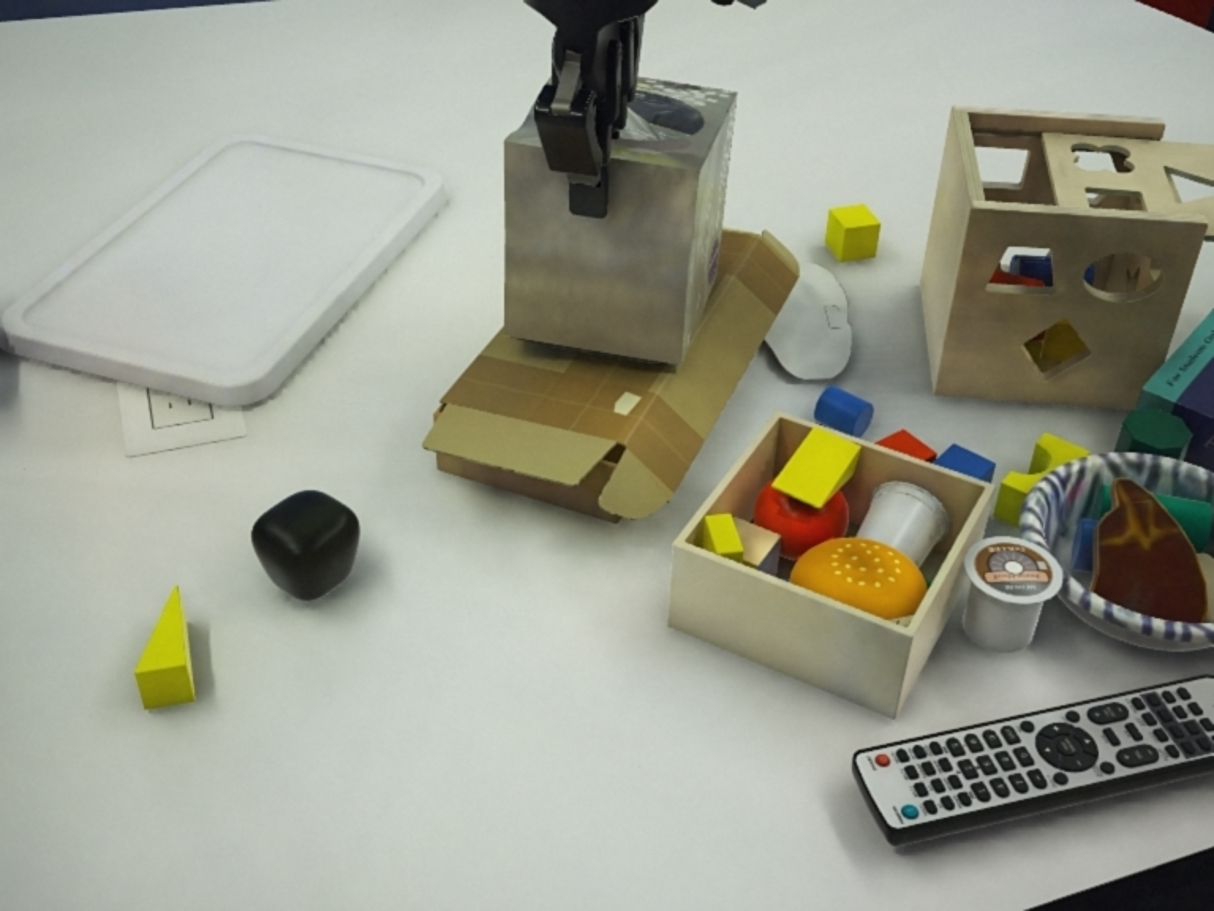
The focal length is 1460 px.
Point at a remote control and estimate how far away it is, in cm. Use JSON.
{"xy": [1170, 726], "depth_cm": 71.9}
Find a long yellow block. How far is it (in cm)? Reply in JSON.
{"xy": [813, 481], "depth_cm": 79.8}
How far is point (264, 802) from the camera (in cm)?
70.3
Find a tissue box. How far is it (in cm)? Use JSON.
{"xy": [596, 306], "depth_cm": 86.4}
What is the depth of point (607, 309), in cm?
86.3
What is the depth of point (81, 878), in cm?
66.8
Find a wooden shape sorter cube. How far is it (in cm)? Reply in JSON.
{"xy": [1134, 220], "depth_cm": 86.8}
